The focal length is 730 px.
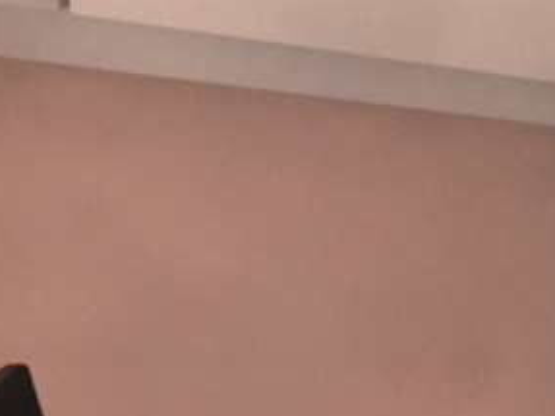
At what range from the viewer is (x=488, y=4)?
432mm

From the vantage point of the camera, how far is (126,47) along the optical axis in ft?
1.663

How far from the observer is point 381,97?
1.833ft

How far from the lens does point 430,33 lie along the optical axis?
1.503ft

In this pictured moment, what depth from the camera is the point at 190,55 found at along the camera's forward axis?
51.3cm

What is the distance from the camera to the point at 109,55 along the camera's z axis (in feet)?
1.692

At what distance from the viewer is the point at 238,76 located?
1.759 ft

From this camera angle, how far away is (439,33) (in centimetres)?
45.8
